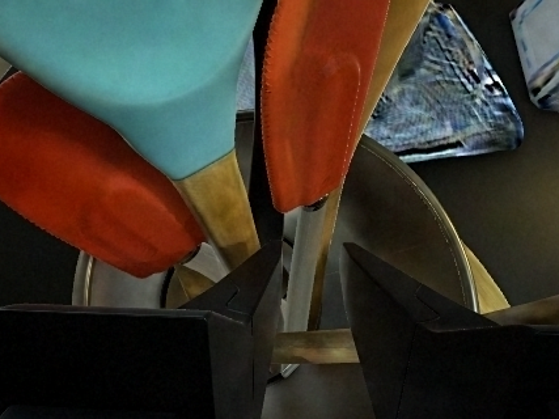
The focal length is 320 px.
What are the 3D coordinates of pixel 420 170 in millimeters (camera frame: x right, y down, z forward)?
(149, -41, 341)

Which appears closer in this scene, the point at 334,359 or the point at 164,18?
the point at 164,18

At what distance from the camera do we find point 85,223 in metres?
0.08

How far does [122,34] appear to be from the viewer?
60 millimetres

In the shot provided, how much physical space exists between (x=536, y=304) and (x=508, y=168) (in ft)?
1.15

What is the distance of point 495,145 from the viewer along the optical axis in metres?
0.36

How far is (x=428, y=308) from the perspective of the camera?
0.06 m

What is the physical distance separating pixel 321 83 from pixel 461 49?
394 millimetres

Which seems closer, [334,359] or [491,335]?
[491,335]

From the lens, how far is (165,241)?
10.5 centimetres

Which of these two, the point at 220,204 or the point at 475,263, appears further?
the point at 475,263

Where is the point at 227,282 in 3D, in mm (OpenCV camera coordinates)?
(-12, 16, 72)

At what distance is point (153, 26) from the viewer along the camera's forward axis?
0.209ft

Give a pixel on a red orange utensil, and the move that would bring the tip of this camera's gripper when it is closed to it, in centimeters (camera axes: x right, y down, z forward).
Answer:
(322, 130), offset (0.2, -3.9, -1.5)

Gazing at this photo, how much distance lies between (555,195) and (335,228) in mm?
326

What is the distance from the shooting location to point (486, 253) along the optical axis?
1.075 feet

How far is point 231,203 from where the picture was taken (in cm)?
9.9

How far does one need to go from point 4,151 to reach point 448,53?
0.45m
